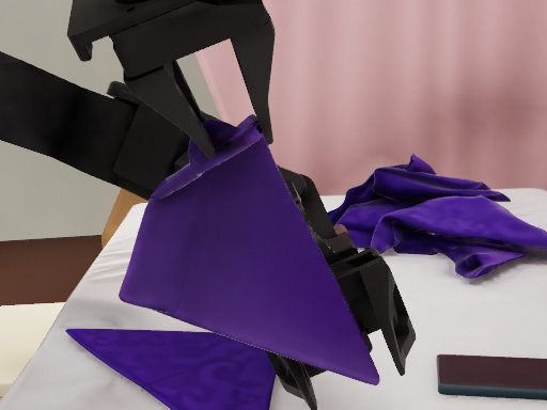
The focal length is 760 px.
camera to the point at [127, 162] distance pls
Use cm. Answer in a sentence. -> From where the picture was taken, the point at [127, 162] is about 77 cm away.
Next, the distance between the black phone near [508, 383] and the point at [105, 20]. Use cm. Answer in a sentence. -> distance from the black phone near [508, 383] to the point at [105, 20] is roughly 50 cm
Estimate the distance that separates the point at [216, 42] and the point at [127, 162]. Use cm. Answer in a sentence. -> The segment joining the point at [216, 42] and the point at [127, 162] has a length of 45 cm.
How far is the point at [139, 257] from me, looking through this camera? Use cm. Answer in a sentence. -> In camera coordinates, the point at [139, 257] has a depth of 45 cm.
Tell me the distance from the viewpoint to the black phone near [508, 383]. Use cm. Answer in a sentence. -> From the viewpoint of this photo, the black phone near [508, 383] is 67 cm away.
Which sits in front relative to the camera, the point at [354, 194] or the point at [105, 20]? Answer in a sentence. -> Measured from the camera, the closer of the point at [354, 194] and the point at [105, 20] is the point at [105, 20].
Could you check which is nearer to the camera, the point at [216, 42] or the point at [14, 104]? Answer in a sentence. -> The point at [216, 42] and the point at [14, 104] differ in depth, and the closer of them is the point at [216, 42].
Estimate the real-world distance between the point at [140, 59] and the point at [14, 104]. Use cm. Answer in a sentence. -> The distance from the point at [140, 59] to the point at [14, 104] is 49 cm.
